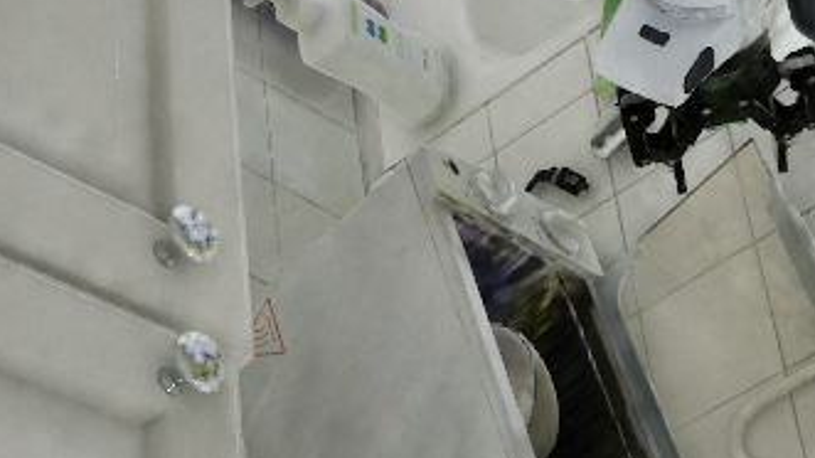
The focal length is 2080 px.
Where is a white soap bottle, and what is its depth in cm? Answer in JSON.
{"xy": [336, 33], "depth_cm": 172.5}
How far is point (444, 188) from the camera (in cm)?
146.2
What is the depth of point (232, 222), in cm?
110.1
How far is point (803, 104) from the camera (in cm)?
145.9
